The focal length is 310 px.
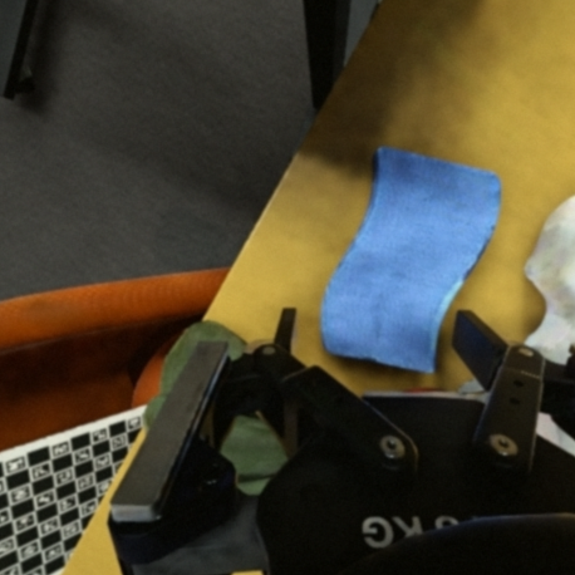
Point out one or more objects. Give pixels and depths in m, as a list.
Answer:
- blue sponge (404, 314): 0.153 m

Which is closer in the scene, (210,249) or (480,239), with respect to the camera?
(480,239)

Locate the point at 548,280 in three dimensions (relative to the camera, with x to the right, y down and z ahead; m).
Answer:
(0.135, -0.004, 0.143)

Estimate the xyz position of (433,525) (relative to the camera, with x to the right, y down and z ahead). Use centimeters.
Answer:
(2.9, 4.6, 5.9)

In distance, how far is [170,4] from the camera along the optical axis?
857 millimetres

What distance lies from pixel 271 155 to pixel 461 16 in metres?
0.787

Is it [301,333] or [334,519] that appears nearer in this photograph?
[334,519]

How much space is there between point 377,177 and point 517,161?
0.083 metres

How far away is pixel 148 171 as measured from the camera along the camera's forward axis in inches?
37.01

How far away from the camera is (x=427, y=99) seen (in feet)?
0.504

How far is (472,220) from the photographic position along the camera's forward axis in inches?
5.53

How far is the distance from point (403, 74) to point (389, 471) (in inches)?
7.06

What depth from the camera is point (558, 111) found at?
145mm

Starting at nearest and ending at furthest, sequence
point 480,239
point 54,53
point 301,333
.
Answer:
1. point 480,239
2. point 301,333
3. point 54,53

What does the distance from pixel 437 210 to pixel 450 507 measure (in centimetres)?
12.2

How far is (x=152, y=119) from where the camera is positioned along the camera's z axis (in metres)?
0.914

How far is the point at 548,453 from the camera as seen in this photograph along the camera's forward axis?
7.0 cm

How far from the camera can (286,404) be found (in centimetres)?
9.8
